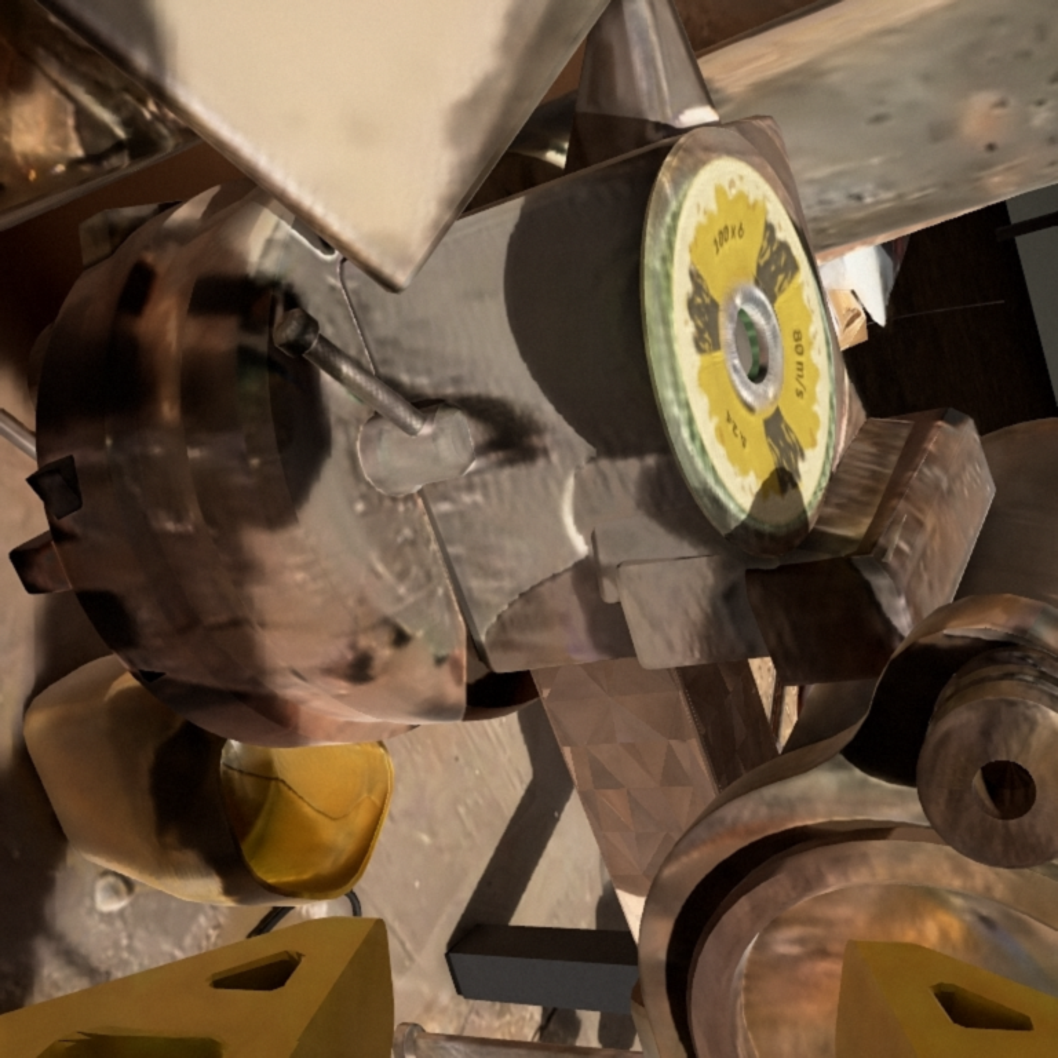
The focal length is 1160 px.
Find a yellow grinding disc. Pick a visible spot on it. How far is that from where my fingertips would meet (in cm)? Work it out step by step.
Where the fingertips would meet: pixel (604, 976), depth ≈ 9.4 cm
Yellow grinding disc: pixel (711, 211), depth ≈ 21.9 cm
Ahead = object depth - fingertip depth = 21.9 - 9.4 = 12.5 cm
Right of the fingertips ≈ 2.9 cm
Down from the fingertips ≈ -9.7 cm
Total distance = √(ahead² + right² + down²) = √(12.5² + 2.9² + (-9.7)²) = 16.1 cm
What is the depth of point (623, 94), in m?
0.257
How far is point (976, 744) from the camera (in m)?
0.163
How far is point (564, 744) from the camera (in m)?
0.320
